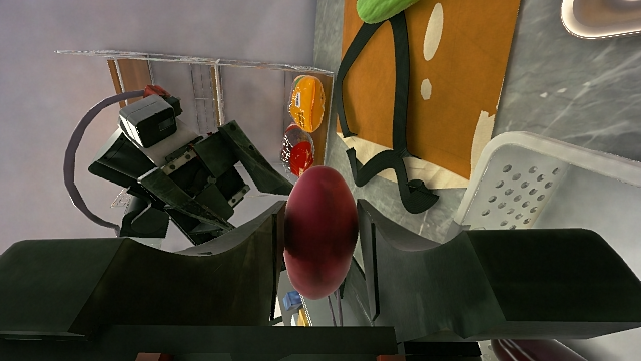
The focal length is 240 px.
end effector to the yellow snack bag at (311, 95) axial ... 37.4 centimetres
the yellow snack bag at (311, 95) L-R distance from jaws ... 2.2 centimetres to the left
